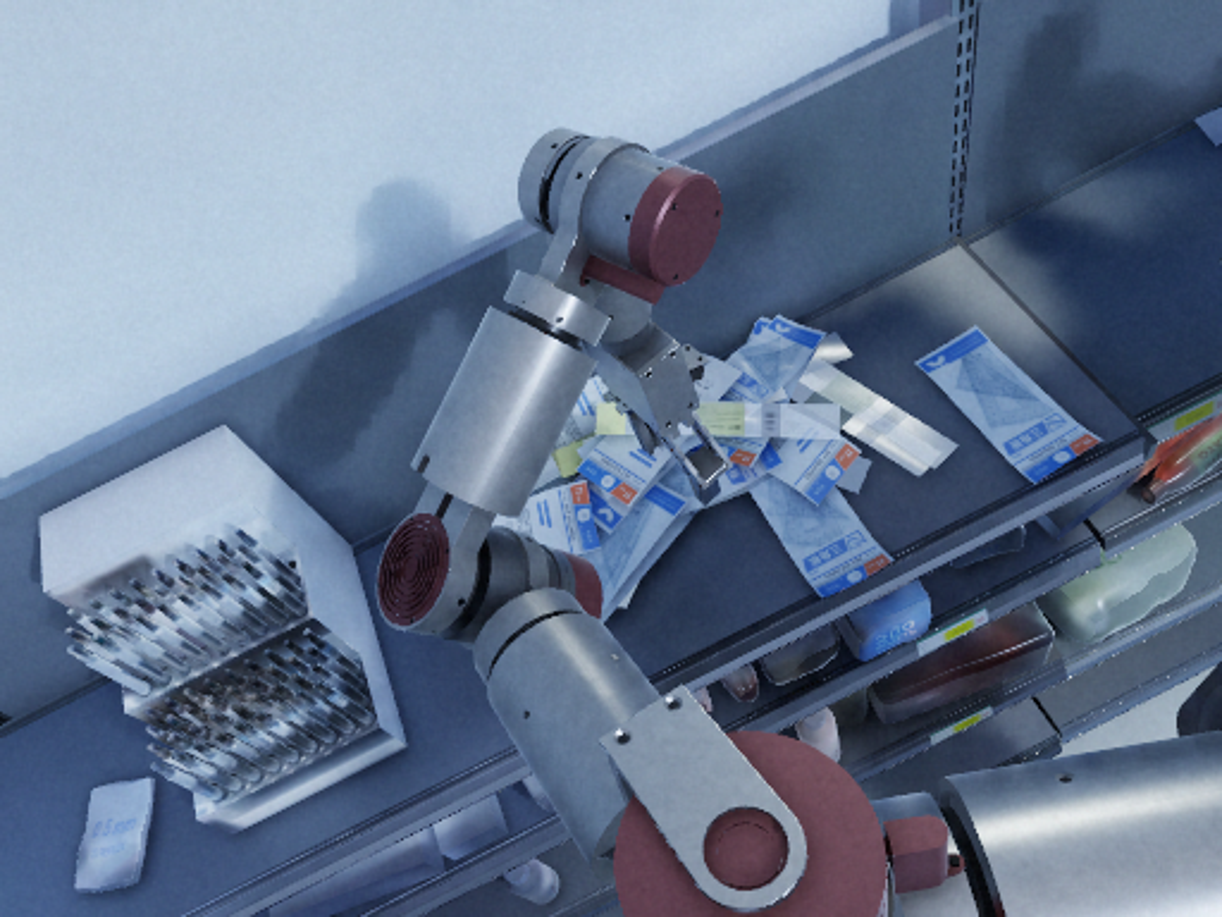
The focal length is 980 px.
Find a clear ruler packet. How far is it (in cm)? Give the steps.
Position in the image: (881, 414)
Opposite edges: (811, 372), (947, 457)
Apparent span = √((947 - 811)² + (457 - 372)²) = 160 px
Physical span ≈ 17.0 cm
Depth = focal length × physical span / apparent span = 980 × 17.0 / 160 = 104.1 cm
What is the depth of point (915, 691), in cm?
135.4
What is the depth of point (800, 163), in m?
0.93
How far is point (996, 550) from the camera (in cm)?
111.7
